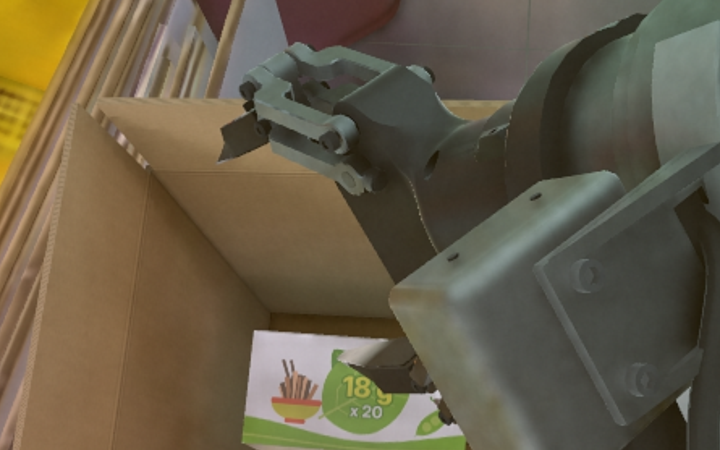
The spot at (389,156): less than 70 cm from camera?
Yes.
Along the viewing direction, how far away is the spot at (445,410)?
35.2 cm.
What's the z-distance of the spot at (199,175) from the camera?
56.3 cm.
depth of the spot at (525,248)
17.9 cm.
